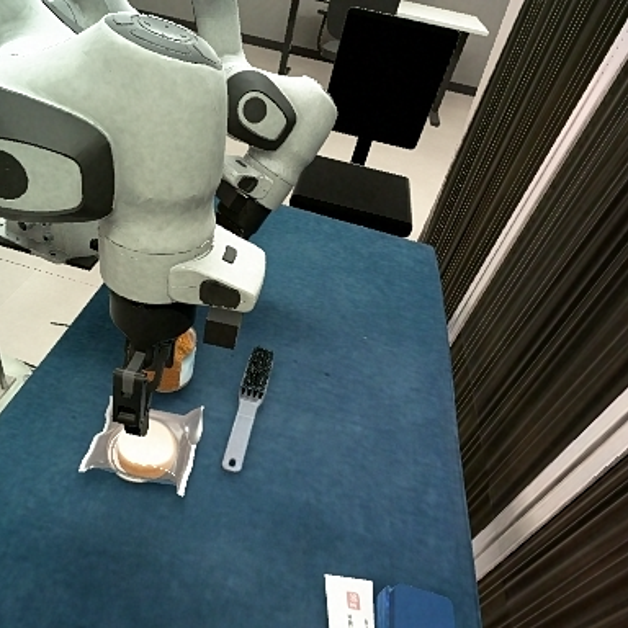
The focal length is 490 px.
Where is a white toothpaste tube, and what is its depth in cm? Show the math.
Position in the image: (352, 596)
Endpoints: (327, 601), (372, 601)
Size in the image = 372 − 327 = 45 px
Actual size ≈ 5.0 cm
Depth = focal length × actual size ÷ size in the image = 490 × 5.0 ÷ 45 = 54.4 cm
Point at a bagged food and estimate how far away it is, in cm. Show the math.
Position in the image: (174, 435)
Endpoints: (103, 429), (194, 451)
Size in the image = √((194 − 103)² + (451 − 429)²) = 94 px
Actual size ≈ 11.7 cm
Depth = focal length × actual size ÷ size in the image = 490 × 11.7 ÷ 94 = 61.0 cm
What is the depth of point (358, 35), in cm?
174.5
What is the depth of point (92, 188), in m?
0.30
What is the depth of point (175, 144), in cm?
29.1
